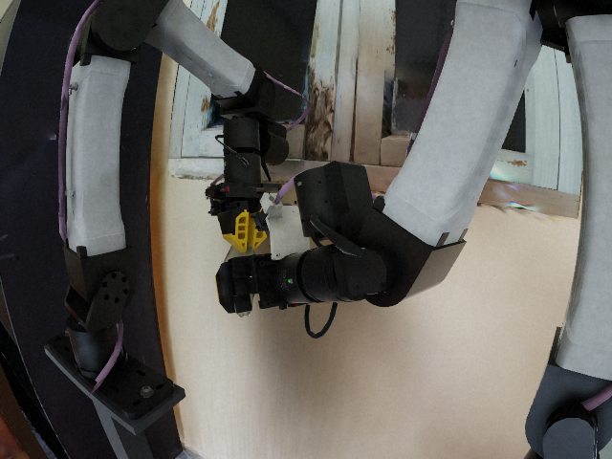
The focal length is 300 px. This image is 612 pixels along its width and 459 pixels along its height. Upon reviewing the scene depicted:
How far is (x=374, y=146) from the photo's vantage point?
55.3 centimetres

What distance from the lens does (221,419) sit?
80.2 centimetres

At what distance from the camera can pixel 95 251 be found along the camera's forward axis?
244 mm

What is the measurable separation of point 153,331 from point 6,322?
0.421 meters

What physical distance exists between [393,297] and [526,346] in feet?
1.695

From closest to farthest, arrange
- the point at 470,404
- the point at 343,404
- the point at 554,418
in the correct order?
the point at 554,418 → the point at 470,404 → the point at 343,404

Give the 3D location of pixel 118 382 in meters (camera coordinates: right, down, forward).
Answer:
(-0.203, 0.165, 0.253)

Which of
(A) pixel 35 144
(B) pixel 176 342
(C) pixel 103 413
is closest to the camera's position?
(C) pixel 103 413

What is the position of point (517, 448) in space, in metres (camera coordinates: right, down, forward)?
(0.528, 0.547, 0.478)

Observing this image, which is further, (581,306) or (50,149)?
(50,149)

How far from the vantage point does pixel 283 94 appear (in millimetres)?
612

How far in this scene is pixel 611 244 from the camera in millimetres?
98

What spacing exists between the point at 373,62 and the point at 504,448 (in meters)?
0.946

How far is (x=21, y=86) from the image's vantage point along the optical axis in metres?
0.327

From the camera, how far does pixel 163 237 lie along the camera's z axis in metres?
0.778

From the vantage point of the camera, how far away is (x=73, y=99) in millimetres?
215

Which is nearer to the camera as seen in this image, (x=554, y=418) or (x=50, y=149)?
(x=554, y=418)

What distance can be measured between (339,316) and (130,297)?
1.463 ft

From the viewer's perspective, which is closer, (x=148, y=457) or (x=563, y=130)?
(x=148, y=457)

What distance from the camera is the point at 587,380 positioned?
3.83 inches

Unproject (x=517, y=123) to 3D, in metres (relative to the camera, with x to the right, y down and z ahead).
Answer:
(0.408, -0.203, 0.458)

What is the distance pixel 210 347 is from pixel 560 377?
82.2 centimetres

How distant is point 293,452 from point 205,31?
3.257 feet
